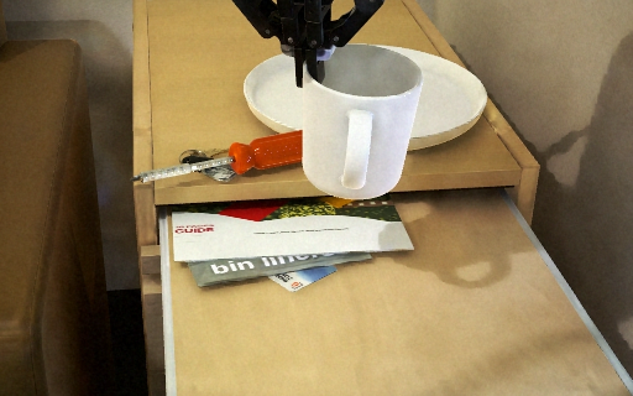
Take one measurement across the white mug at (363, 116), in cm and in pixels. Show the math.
Real size ≈ 12.6 cm
Edge pixels: (363, 44), (363, 199)
Size in the image = 199 - 44 = 155 px
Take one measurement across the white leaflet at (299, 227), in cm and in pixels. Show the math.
Real size ≈ 21.2 cm
Edge pixels: (173, 234), (401, 222)
Size in the image = sqrt((401 - 173)^2 + (234 - 222)^2) = 228 px
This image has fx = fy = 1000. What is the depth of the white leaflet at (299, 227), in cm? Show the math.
Depth = focal length * real size / size in the image = 1000 * 21.2 / 228 = 93.0 cm
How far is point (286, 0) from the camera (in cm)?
72.8
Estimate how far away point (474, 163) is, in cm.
98.6
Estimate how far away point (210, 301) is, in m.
0.83
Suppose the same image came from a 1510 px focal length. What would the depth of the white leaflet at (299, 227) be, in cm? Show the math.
Depth = focal length * real size / size in the image = 1510 * 21.2 / 228 = 140.4 cm
